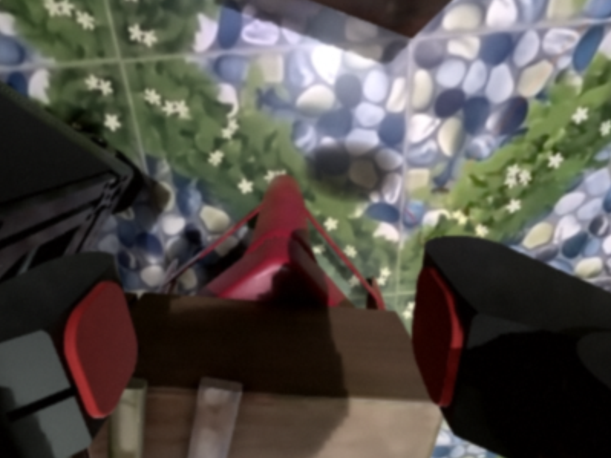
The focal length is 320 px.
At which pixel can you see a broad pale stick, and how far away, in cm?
(210, 408), 17.6 cm

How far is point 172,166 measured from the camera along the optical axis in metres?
0.492

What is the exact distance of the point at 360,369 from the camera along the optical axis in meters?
0.213

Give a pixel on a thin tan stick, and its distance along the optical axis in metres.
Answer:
(132,400), 0.170 metres

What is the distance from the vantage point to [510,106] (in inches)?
19.60

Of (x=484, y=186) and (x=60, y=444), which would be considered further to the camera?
(x=484, y=186)

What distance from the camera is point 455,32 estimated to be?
0.462 m

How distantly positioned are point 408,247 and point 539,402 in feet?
1.668

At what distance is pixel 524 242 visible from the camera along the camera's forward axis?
0.572 m

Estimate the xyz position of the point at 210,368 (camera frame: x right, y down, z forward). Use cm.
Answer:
(-6.1, 9.0, 19.7)

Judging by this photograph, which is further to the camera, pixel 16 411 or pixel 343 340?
pixel 343 340

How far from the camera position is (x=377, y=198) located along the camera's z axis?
53.0cm

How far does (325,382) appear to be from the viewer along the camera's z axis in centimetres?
19.9

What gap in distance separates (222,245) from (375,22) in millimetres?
397

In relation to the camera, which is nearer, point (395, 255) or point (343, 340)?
point (343, 340)

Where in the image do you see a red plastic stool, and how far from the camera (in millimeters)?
(267, 259), 277 millimeters

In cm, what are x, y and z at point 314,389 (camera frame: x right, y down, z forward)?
(0.5, 9.9, 19.2)

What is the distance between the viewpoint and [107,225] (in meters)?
0.515

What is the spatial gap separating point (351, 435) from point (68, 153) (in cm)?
26.6

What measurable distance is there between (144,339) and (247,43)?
1.332 ft
